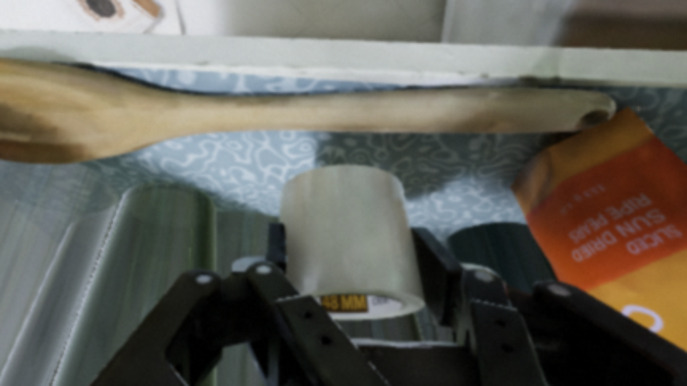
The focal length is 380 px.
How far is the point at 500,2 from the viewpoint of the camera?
0.369m

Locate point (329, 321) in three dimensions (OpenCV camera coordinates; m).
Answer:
(-0.006, 0.030, 0.095)

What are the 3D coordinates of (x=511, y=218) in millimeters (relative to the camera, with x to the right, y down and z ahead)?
(112, 14, 318)

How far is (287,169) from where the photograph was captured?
0.227m

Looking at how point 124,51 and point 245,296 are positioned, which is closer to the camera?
point 245,296

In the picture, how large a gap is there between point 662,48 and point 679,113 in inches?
5.32

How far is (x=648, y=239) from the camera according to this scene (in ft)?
0.640

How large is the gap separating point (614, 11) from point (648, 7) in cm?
1.9

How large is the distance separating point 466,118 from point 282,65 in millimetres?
83

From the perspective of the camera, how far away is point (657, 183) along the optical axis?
19.3 cm

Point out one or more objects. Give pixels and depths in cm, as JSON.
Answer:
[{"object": "wooden utensil", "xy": [3, 91], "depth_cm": 13.2}]

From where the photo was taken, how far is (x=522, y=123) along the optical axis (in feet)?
0.602

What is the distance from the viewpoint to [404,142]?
21.6cm

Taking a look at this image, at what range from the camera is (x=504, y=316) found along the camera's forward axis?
10.9cm

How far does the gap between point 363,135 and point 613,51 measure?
11.8 cm

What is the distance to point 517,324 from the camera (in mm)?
107

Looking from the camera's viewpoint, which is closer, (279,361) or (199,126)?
(279,361)

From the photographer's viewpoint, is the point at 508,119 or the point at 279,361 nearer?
the point at 279,361
